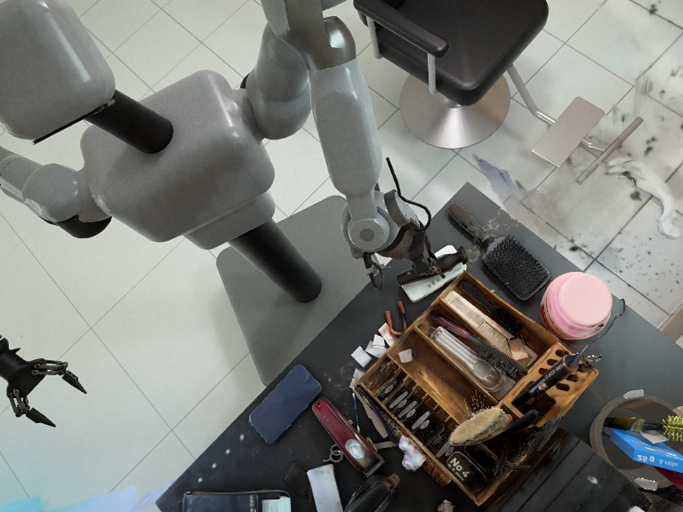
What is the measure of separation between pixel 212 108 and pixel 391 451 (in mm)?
743

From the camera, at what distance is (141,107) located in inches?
34.84

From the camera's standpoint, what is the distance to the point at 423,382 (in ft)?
3.70

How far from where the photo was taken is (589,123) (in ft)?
6.50

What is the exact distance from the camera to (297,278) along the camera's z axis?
174.7 centimetres

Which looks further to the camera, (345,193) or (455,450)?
(455,450)

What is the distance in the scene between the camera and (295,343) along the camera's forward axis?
1964 millimetres

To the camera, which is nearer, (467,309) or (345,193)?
(345,193)

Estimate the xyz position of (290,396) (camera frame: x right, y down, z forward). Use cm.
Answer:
(-10.8, 29.8, 116.2)

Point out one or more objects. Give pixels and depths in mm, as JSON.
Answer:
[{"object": "maroon hair clipper", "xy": [358, 451], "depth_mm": 1065}, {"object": "black paddle brush", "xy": [507, 260], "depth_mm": 1152}, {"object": "white squeeze tube", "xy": [326, 479], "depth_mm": 1061}, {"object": "beige bristle brush", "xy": [477, 425], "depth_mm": 903}, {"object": "hairbrush", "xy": [443, 321], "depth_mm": 1129}]

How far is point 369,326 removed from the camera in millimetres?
1186

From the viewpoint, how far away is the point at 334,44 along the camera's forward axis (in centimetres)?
70.7

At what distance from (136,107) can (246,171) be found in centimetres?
23.0

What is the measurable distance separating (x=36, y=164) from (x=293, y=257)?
29.25 inches

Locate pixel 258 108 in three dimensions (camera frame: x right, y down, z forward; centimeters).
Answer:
(-14.4, -25.7, 95.2)

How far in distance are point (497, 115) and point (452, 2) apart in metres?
0.58

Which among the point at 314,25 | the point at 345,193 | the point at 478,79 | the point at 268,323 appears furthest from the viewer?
the point at 268,323

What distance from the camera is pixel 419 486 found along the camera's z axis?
3.523 ft
